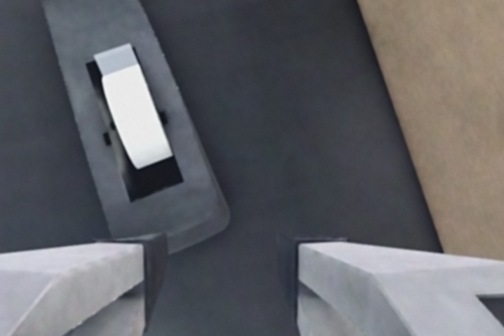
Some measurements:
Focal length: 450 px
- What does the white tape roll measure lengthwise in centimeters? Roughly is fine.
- about 6 cm
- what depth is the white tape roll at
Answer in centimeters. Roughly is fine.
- about 23 cm
